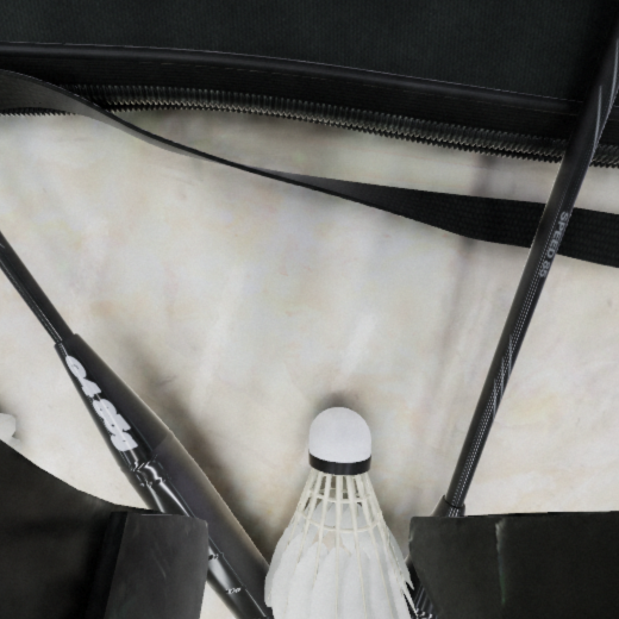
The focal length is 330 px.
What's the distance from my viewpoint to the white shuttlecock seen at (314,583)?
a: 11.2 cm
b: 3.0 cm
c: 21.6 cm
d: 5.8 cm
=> a: 11.2 cm
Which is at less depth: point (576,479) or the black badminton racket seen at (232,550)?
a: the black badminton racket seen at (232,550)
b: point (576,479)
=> a: the black badminton racket seen at (232,550)
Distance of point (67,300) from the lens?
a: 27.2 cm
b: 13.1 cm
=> b: 13.1 cm
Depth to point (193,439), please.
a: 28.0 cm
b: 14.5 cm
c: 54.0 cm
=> b: 14.5 cm
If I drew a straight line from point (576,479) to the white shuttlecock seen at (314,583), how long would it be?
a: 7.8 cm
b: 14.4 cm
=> b: 14.4 cm
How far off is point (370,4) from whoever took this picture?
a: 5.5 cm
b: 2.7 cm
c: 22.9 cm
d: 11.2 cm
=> d: 11.2 cm
